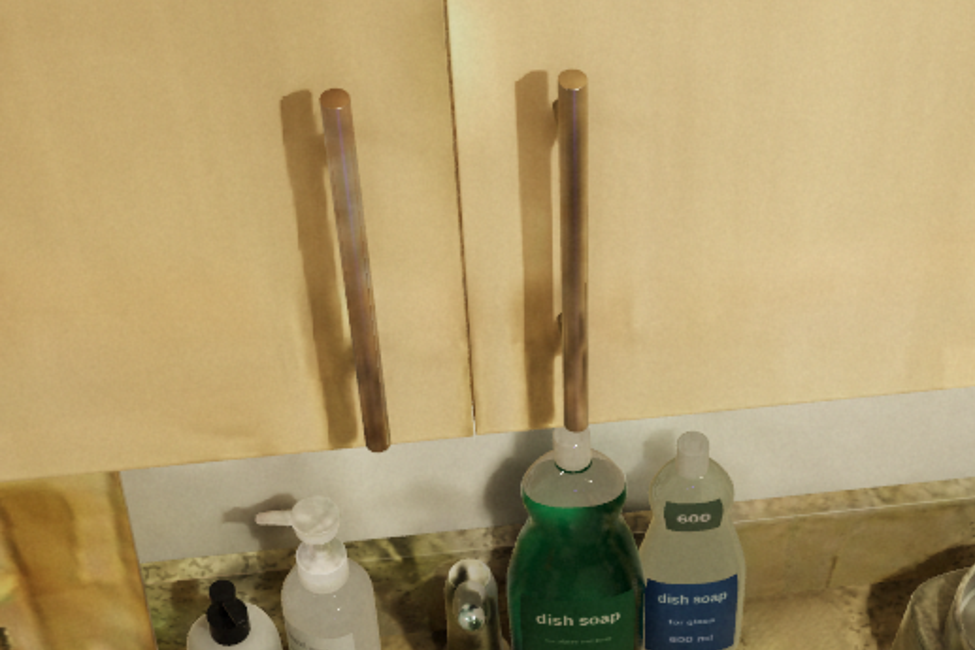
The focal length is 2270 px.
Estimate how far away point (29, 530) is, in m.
1.390
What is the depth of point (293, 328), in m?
0.988
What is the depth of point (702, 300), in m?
1.018
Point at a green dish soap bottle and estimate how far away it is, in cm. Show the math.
Pixel: (549, 605)
Opposite edges: (507, 569), (643, 569)
Apparent size = 643 − 507 = 136 px
Physical size ≈ 9.5 cm
Distance = focal length × physical size / apparent size = 2270 × 9.5 / 136 = 158.6 cm
